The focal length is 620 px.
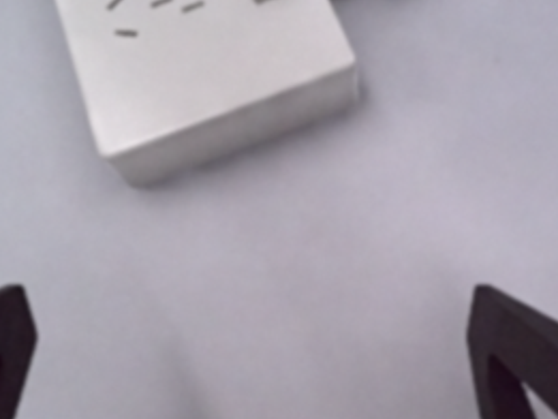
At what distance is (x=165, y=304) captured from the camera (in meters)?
0.200

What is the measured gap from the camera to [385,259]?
19.5 centimetres

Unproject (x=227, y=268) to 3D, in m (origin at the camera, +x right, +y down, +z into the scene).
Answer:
(-0.016, 0.020, 0.201)

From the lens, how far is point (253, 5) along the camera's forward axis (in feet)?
0.683

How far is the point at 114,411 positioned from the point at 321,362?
0.065 m

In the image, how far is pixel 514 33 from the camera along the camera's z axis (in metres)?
0.219

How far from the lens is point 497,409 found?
107 millimetres

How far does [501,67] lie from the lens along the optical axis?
0.215 meters

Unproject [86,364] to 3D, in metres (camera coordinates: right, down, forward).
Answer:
(-0.060, 0.050, 0.196)

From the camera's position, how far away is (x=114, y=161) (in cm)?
19.8

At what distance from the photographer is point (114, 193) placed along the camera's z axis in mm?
218
